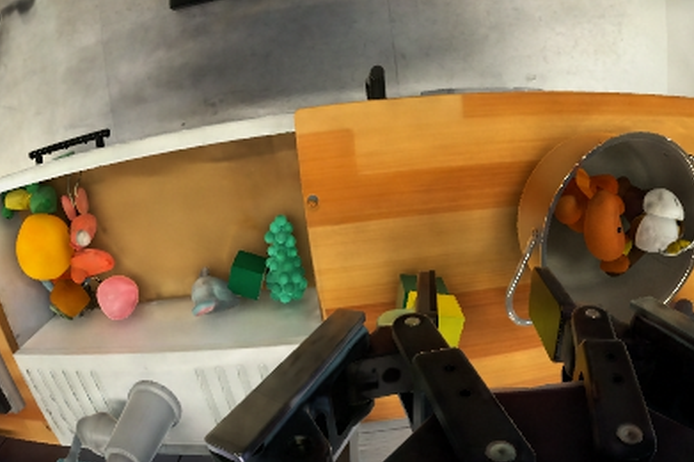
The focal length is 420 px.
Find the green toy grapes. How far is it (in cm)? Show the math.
Location: (281, 262)
Edges: (284, 216), (287, 303)
Apparent size = sqrt((287 - 284)^2 + (303 - 216)^2) = 87 px
True size: about 7.4 cm
Depth = focal length * true size / apparent size = 420 * 7.4 / 87 = 35.7 cm
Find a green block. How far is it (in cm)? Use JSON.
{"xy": [240, 276], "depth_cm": 34.7}
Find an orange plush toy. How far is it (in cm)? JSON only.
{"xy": [595, 217], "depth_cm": 22.3}
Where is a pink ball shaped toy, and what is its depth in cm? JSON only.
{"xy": [118, 295], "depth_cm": 32.3}
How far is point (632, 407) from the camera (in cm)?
7.3
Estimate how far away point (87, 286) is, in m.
0.355
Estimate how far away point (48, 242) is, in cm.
28.2
